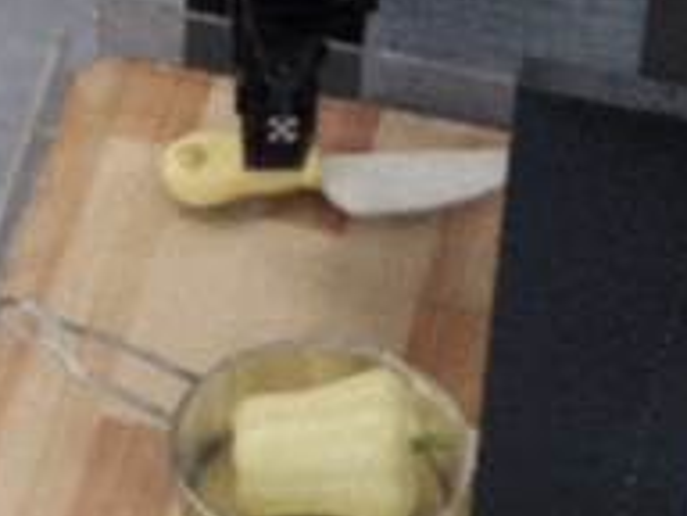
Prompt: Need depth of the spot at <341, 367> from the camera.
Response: 2.13 m.

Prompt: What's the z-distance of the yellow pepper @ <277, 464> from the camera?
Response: 2.08 m.

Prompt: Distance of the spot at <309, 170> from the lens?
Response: 2.21 m.

